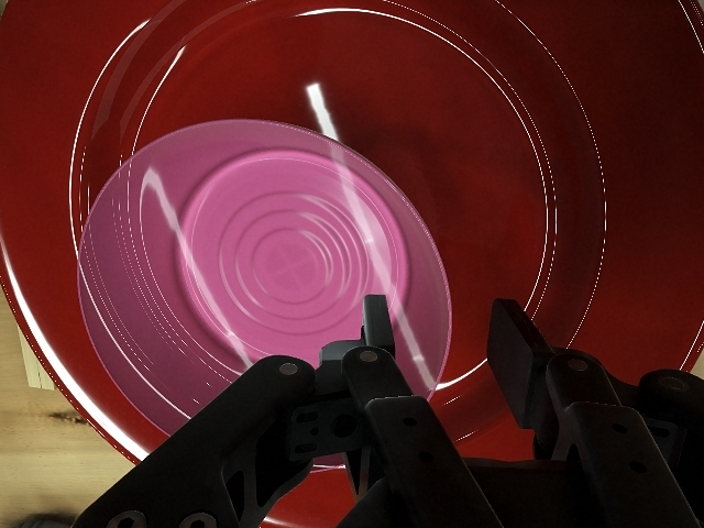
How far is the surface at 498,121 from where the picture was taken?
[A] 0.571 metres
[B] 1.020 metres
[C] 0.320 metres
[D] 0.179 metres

[D]

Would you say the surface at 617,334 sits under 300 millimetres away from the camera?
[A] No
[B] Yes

[B]

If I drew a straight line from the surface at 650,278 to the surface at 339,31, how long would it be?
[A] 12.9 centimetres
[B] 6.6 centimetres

[A]

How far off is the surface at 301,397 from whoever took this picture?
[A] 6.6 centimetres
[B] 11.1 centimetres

[B]

